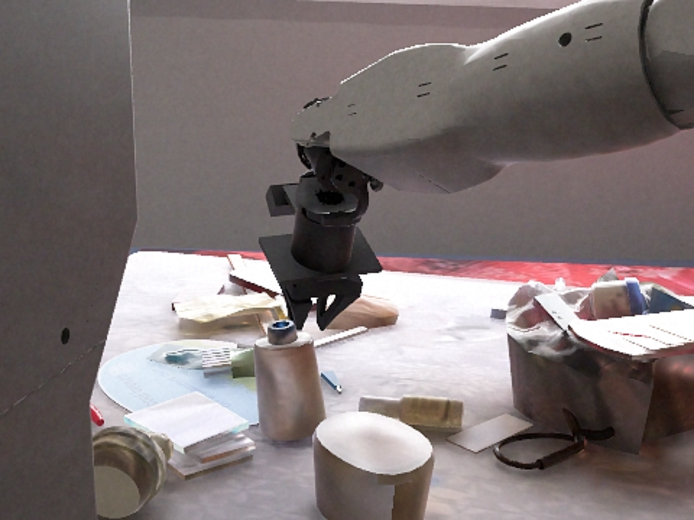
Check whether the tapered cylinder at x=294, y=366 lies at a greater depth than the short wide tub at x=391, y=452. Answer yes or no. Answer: Yes
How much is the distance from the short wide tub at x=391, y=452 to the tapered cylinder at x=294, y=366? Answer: 156 mm
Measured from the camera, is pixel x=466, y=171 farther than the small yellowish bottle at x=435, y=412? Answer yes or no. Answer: No
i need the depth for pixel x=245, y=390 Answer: 982 mm
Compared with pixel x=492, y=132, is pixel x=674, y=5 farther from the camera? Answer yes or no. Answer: No
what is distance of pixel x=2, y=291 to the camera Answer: 399 mm
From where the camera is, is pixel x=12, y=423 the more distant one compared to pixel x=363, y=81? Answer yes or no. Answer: No
